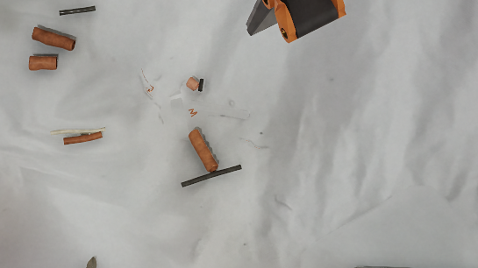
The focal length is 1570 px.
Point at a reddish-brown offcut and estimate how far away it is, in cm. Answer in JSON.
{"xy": [200, 141], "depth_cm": 94.1}
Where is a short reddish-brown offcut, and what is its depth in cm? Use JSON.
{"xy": [39, 65], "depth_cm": 97.7}
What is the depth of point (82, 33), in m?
0.995
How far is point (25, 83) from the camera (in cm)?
97.9
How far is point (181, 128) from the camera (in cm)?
95.5
